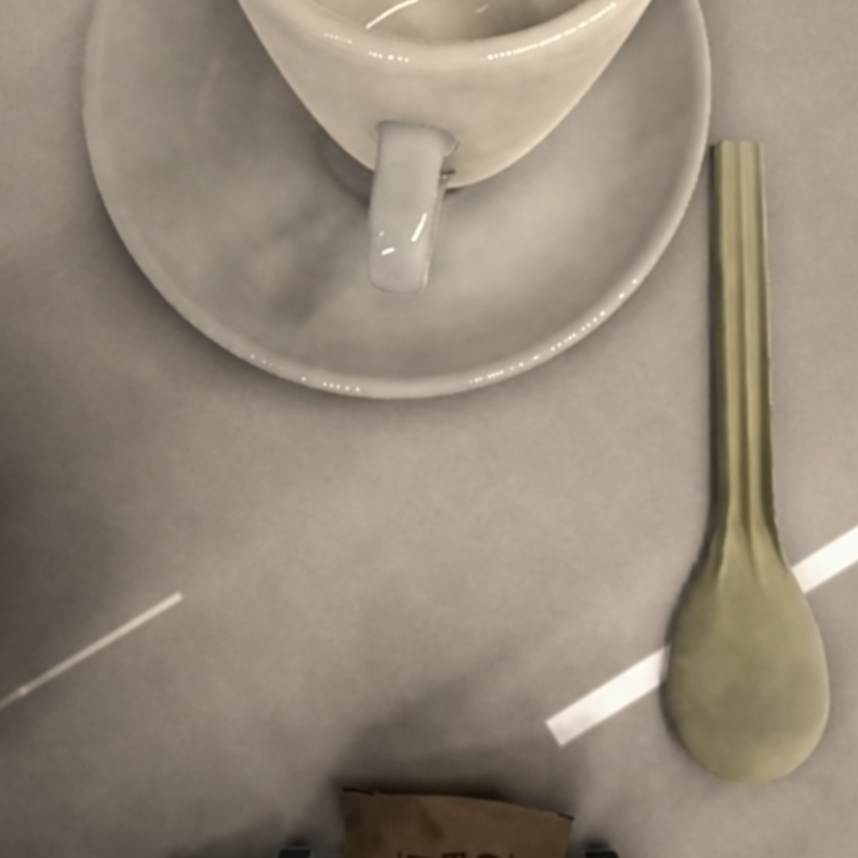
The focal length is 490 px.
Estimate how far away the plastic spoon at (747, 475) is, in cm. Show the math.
Real size ≈ 14.4 cm
Opposite edges: (747, 141), (747, 783)
Size in pixels = 783 - 141 = 642 px
Distance from the camera = focal length × real size / size in pixels = 490 × 14.4 / 642 = 11.0 cm
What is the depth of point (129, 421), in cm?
11.2
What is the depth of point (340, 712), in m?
0.110
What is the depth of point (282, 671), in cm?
11.1
